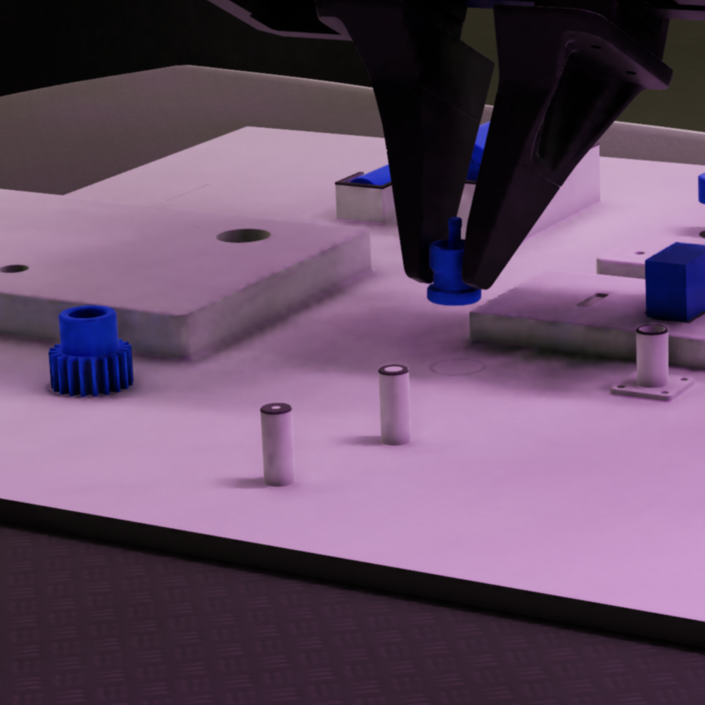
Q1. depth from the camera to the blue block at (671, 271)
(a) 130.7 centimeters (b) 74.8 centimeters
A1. b

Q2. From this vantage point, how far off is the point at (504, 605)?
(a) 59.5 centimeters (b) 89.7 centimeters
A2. a

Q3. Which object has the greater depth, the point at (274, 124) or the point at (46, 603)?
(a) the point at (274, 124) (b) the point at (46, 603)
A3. a

